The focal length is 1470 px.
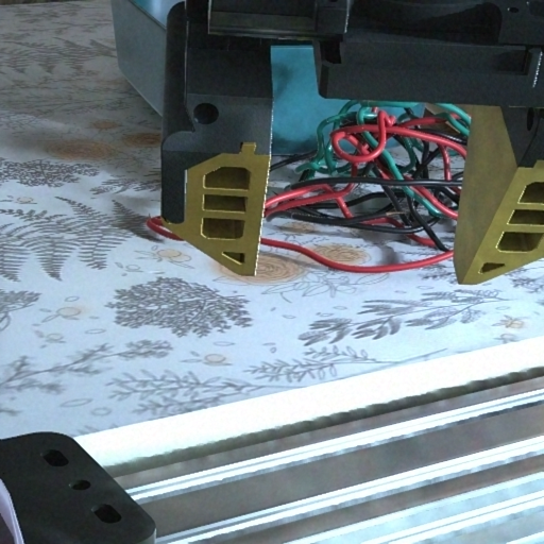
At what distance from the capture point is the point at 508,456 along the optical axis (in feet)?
1.69

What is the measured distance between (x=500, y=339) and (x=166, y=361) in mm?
139

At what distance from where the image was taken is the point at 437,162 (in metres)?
0.83

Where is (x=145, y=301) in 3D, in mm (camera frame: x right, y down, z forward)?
(-53, 12, 613)

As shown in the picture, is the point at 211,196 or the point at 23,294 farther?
the point at 23,294

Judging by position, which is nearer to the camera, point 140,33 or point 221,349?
point 221,349

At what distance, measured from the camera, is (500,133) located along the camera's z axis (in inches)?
14.42

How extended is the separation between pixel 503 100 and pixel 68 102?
0.60 m

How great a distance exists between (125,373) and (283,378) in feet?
0.19

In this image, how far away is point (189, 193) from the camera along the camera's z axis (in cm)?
35.8

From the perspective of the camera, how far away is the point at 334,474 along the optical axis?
0.48 m

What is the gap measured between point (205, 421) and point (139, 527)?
13.4 centimetres

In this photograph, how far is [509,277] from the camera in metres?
0.66

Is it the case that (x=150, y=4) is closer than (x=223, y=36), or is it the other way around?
(x=223, y=36)

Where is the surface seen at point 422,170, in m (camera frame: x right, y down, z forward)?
(0.075, -0.051, 0.734)

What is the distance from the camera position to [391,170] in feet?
2.25

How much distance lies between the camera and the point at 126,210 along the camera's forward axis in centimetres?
72.0
